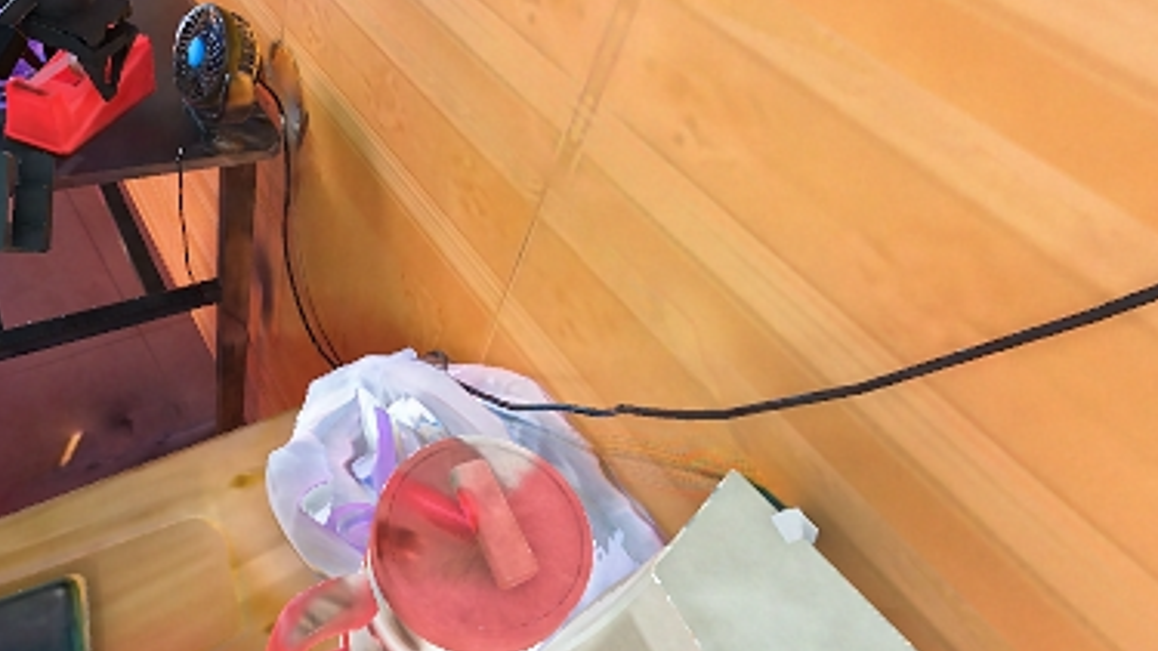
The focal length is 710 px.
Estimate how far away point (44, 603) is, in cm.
43.6
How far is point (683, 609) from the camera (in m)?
0.463
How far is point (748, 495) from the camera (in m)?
0.398
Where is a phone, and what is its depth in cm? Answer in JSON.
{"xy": [35, 649], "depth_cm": 41.9}
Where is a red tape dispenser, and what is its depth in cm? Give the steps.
Location: (75, 109)
Opposite edges: (3, 131), (154, 80)
Size in pixels = √((154 - 3)² + (131 - 80)²) = 159 px
Physical size ≈ 15.4 cm
Distance = focal length × physical size / size in pixels = 710 × 15.4 / 159 = 68.8 cm
